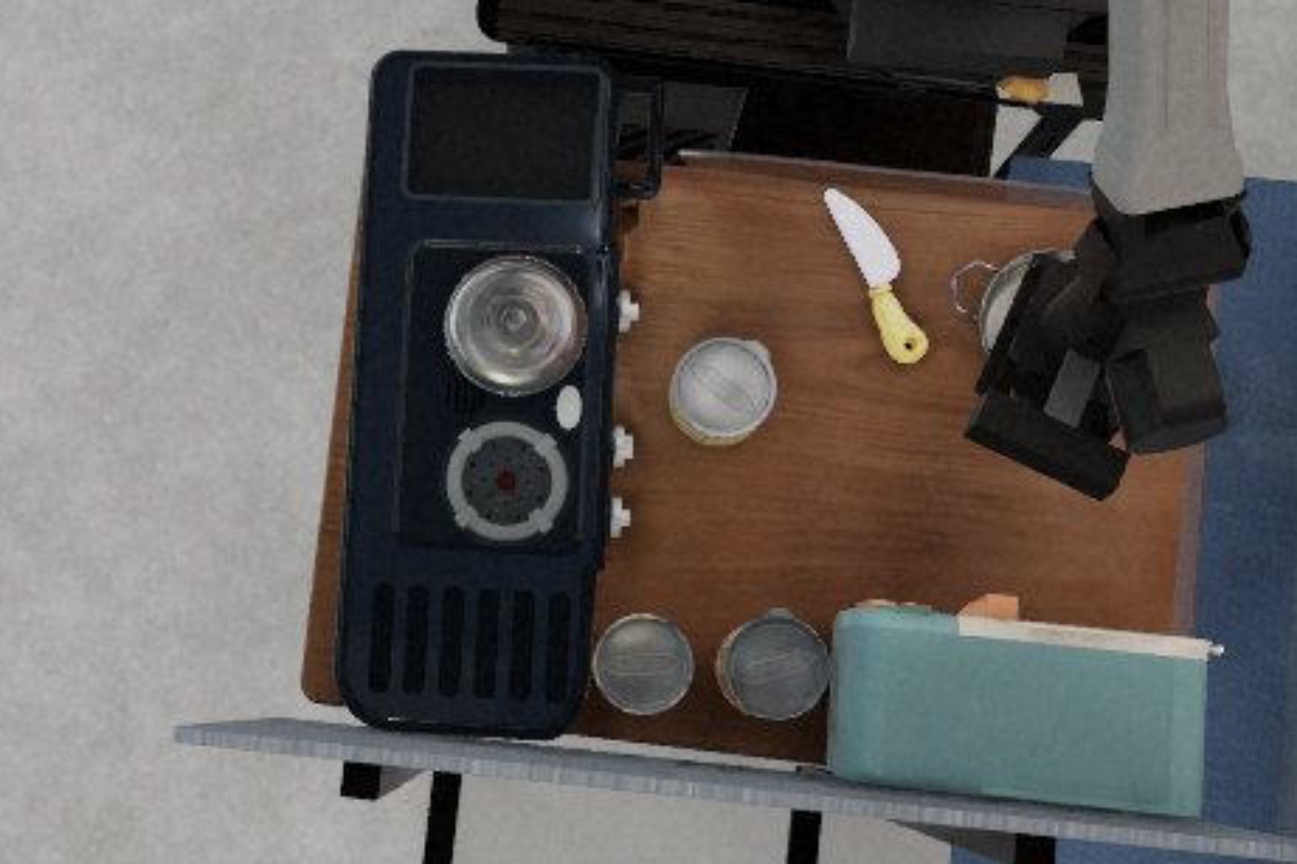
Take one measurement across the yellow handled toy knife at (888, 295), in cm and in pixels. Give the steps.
Physical size ≈ 12.3 cm
Endpoints: (848, 197), (915, 359)
Apparent size = √((915 − 848)² + (359 − 197)²) = 175 px
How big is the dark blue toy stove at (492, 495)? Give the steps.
Physical size ≈ 46.4 cm
Endpoints: (477, 737), (520, 53)
Apparent size = √((520 − 477)² + (737 − 53)²) = 685 px
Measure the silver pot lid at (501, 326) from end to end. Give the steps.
Physical size ≈ 9.4 cm
Endpoints: (445, 326), (587, 326)
Apparent size = 587 − 445 = 142 px
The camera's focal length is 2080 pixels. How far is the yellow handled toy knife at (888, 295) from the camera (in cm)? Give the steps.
Distance = focal length × physical size / apparent size = 2080 × 12.3 / 175 = 146.2 cm
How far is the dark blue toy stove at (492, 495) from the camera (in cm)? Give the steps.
Distance = focal length × physical size / apparent size = 2080 × 46.4 / 685 = 140.9 cm
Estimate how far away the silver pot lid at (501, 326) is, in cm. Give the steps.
Distance = focal length × physical size / apparent size = 2080 × 9.4 / 142 = 137.7 cm
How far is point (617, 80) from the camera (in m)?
1.414
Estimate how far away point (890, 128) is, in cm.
201.6
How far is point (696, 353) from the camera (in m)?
1.378
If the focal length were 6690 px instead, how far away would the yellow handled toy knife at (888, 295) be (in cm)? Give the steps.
Distance = focal length × physical size / apparent size = 6690 × 12.3 / 175 = 470.2 cm
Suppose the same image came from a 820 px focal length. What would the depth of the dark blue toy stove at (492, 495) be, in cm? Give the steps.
Distance = focal length × physical size / apparent size = 820 × 46.4 / 685 = 55.5 cm
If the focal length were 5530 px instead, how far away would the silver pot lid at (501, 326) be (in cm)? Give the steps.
Distance = focal length × physical size / apparent size = 5530 × 9.4 / 142 = 366.1 cm
